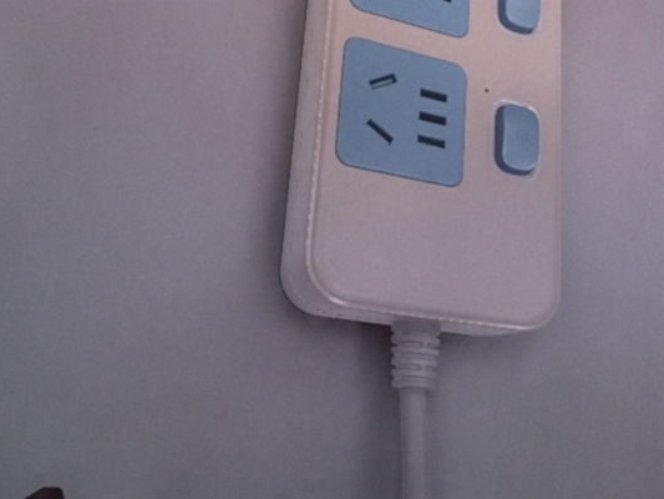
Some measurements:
the point at <243, 474> distance from viewpoint: 161 millimetres
the white power strip @ <374, 216> depth: 155 millimetres
the point at <462, 387> z-depth: 186 millimetres
the point at <540, 371> z distance from camera: 195 millimetres
line length the point at <126, 206> to the white power strip @ <374, 216>: 63 millimetres
viewer distance to the point at <126, 206>: 165 millimetres
the point at <462, 387> to the point at <285, 50> dist: 109 millimetres
